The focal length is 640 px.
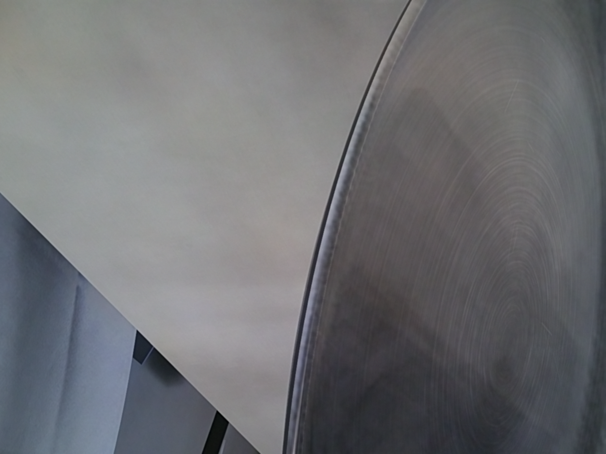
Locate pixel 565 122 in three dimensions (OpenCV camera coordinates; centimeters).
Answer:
(9.5, -3.8, 23.3)

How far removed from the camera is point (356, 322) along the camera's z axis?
13.6cm

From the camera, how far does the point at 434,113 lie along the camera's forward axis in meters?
0.156

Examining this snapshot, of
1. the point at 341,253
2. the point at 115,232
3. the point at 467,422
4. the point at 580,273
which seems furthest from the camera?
the point at 115,232

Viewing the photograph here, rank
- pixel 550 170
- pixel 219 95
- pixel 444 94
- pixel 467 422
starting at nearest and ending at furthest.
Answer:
pixel 444 94, pixel 467 422, pixel 550 170, pixel 219 95

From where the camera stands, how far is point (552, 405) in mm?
249

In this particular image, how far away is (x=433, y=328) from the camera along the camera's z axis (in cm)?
16.5

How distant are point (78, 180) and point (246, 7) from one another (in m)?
0.199

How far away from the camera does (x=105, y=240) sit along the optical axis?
1.624 ft

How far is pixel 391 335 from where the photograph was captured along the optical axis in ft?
0.486

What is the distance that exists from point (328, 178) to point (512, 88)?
0.666 feet

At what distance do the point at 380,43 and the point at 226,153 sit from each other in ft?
0.411

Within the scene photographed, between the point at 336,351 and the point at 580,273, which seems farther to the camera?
the point at 580,273

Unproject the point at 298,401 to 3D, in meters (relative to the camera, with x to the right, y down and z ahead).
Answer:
(-0.001, 0.026, 0.097)

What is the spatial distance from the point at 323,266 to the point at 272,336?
49.4 cm

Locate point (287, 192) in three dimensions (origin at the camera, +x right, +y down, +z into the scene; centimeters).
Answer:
(-1.0, -2.2, 40.7)

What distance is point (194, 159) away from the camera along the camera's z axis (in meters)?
0.397

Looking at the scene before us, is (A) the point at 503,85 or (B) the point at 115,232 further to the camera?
(B) the point at 115,232

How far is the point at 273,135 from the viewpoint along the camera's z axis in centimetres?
36.7

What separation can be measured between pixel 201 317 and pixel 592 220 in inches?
14.99

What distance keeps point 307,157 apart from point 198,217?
0.357 ft

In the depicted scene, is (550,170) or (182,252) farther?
(182,252)

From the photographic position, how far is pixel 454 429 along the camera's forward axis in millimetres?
180
